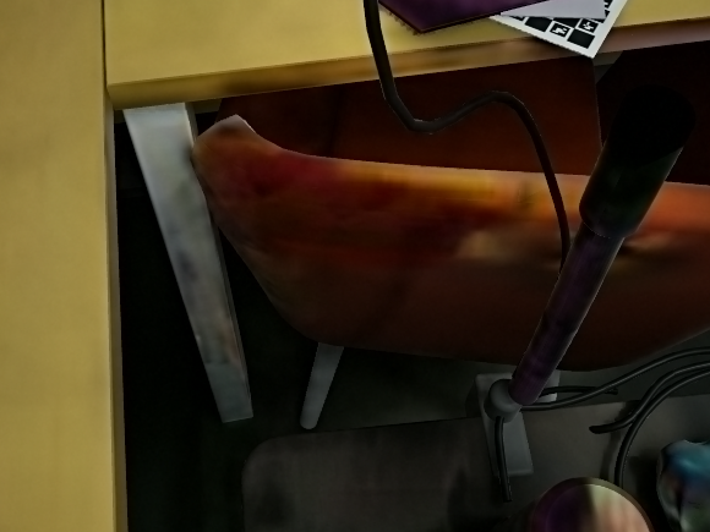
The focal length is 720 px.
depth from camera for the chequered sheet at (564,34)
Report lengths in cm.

60.9 centimeters.

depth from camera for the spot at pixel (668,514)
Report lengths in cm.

36.5 centimeters.

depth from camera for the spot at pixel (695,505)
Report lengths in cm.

35.2 centimeters.

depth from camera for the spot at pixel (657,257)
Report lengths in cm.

53.3 centimeters.

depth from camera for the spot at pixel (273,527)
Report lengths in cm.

37.4 centimeters.

